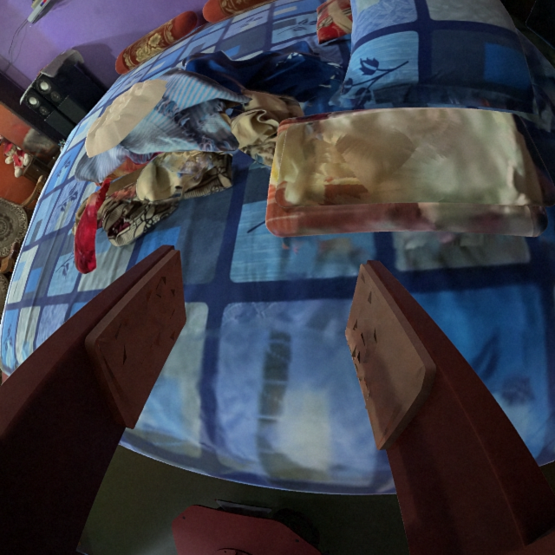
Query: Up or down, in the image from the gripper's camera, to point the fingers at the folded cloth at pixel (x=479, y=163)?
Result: up
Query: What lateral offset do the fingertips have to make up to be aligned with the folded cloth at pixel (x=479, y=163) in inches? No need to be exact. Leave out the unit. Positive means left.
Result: -8
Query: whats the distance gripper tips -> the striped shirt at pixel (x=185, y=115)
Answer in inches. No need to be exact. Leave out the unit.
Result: 17
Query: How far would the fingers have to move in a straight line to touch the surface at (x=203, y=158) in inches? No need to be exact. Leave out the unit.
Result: 16
